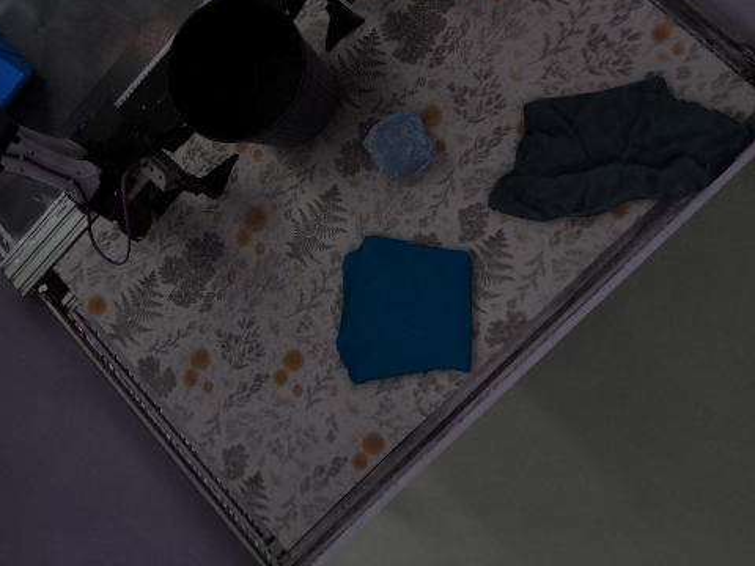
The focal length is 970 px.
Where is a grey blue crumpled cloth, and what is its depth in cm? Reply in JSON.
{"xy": [556, 178], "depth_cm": 158.6}
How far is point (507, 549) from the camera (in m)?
2.300
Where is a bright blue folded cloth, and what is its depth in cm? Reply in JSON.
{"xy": [416, 316], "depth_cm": 165.0}
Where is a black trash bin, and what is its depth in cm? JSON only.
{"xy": [258, 62], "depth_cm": 180.1}
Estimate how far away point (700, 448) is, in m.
2.174
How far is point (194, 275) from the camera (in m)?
1.813
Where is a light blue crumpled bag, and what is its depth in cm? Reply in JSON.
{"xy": [390, 140], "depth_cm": 163.3}
